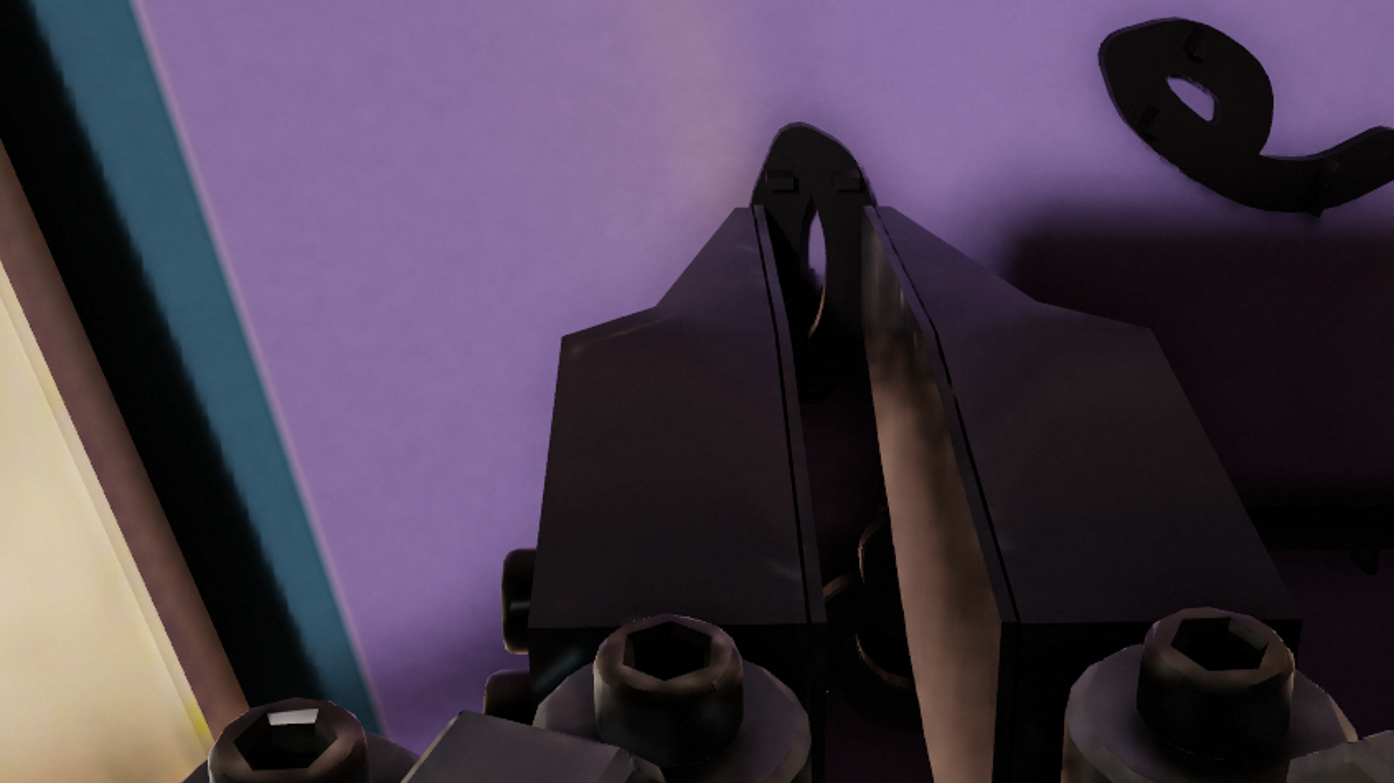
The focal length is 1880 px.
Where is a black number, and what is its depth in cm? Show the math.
Location: (1130, 63)
Edges: (1100, 45), (1365, 194)
Size in pixels = √((1365 − 1100)² + (194 − 45)²) = 304 px
Real size ≈ 2.3 cm
Distance from the camera = focal length × real size / size in pixels = 1880 × 2.3 / 304 = 14.2 cm
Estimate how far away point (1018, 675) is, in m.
0.075
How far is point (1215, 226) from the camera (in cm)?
13.7
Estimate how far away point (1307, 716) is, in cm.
6.7
